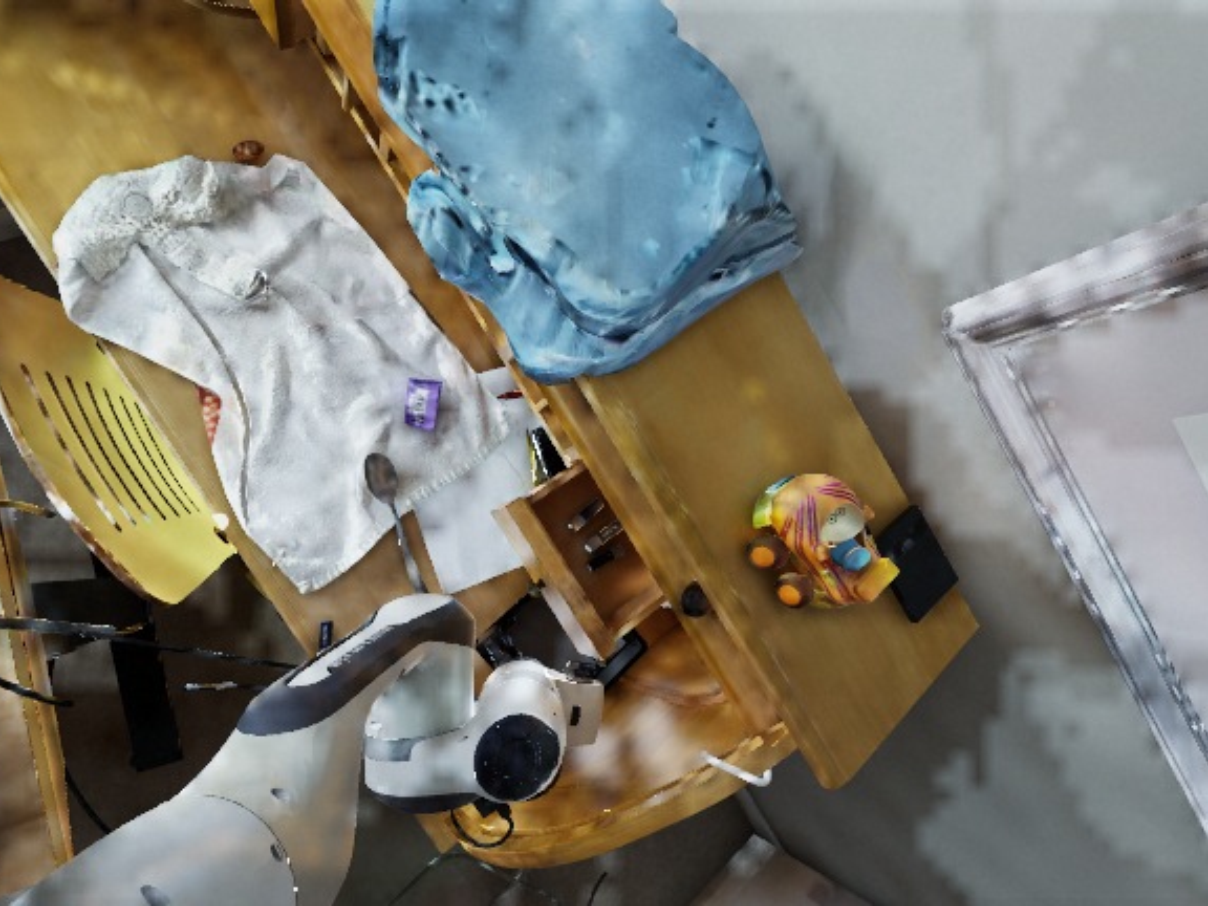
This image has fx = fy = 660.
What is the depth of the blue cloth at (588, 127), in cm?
53.7
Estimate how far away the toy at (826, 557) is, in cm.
57.6
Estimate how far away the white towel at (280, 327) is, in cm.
85.0
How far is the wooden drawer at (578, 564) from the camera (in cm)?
73.6
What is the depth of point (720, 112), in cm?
54.1
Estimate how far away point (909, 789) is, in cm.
109.2
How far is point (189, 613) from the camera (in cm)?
141.2
